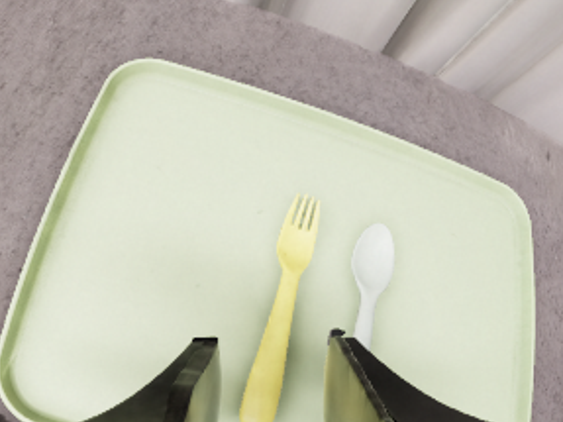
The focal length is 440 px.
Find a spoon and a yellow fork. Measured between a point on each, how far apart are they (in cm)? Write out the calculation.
Spoon: at (367, 248), depth ≈ 30.6 cm
Yellow fork: at (267, 383), depth ≈ 24.8 cm
Difference in the image plane ≈ 10.3 cm
Depth difference = 30.6 − 24.8 = 5.8 cm
Distance = √(difference in the image plane² + depth difference²) = √(10.3² + 5.8²) = 11.8 cm
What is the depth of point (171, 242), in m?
0.27
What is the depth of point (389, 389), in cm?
8.0
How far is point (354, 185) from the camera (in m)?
0.33
